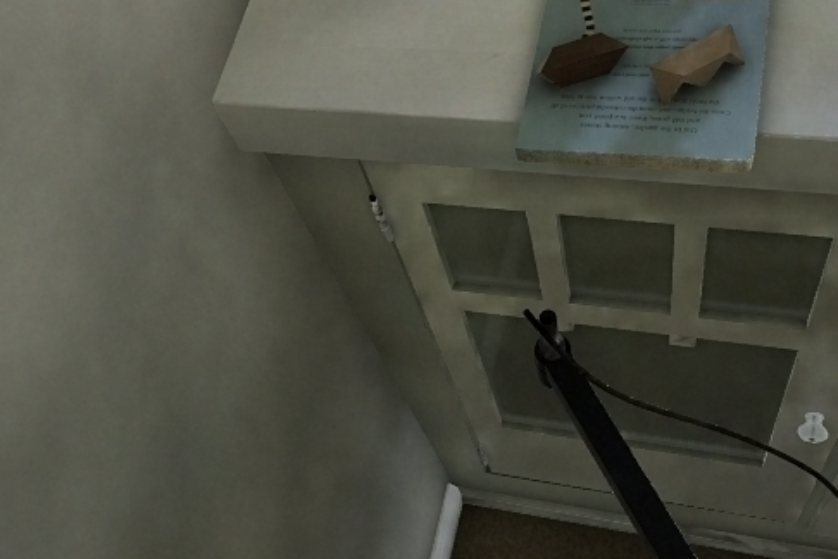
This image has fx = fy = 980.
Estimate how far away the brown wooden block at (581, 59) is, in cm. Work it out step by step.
True span: about 6.6 cm
Edge pixels: (536, 73), (629, 45)
Apparent span = sqrt((629 - 536)^2 + (73 - 45)^2) = 97 px
Distance = focal length * true span / apparent span = 980 * 6.6 / 97 = 66.7 cm
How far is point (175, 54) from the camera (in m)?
0.737
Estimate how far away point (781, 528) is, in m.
1.511
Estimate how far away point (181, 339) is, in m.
0.795
